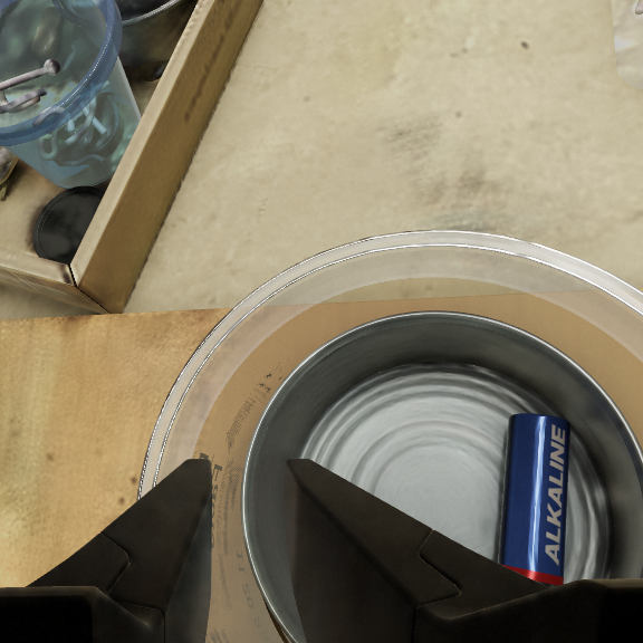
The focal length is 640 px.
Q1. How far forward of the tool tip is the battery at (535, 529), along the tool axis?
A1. 2.9 centimetres

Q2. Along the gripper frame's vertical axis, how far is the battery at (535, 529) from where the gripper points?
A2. 2.7 centimetres down

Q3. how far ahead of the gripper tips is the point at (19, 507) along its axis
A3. 10.6 centimetres

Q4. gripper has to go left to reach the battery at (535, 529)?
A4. no

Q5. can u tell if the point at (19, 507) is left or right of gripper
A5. left

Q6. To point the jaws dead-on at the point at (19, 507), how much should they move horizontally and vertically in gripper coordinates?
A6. 7.1 centimetres left and 6.1 centimetres down

